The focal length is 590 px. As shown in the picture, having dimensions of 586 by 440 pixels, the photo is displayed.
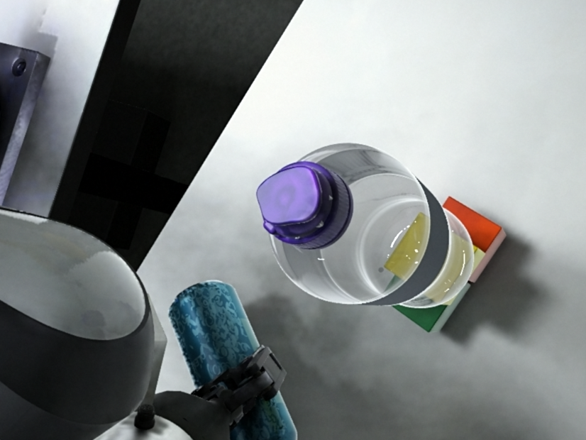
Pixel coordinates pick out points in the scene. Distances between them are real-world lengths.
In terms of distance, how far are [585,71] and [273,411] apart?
384mm

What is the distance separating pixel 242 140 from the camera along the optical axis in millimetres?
623

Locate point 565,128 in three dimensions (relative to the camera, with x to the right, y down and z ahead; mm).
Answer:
(229, -77, 496)

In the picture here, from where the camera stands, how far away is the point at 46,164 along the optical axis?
0.713 m

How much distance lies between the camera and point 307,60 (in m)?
0.606

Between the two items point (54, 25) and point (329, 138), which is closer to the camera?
point (329, 138)

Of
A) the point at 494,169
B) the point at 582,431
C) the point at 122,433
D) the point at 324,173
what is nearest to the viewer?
the point at 324,173

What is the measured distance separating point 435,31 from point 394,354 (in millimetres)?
300

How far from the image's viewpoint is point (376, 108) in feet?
1.864

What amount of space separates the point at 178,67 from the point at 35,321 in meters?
1.482

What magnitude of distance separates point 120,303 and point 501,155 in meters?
0.386

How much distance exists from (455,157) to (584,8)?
0.162 meters

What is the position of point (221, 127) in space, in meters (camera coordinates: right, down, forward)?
(-0.181, -0.235, 1.520)

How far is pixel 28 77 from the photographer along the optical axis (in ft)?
2.366

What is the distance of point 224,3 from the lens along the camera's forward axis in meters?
1.572

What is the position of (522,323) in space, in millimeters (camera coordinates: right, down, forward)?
(191, 87, 487)

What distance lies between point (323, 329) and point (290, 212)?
368 millimetres

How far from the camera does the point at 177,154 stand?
1564 mm

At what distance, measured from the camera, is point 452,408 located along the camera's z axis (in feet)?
1.637

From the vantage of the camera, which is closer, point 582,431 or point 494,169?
point 582,431

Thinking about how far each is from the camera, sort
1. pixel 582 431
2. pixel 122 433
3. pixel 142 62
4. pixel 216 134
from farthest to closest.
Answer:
pixel 142 62 → pixel 216 134 → pixel 582 431 → pixel 122 433

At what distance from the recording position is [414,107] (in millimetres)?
553

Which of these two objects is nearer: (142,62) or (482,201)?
(482,201)
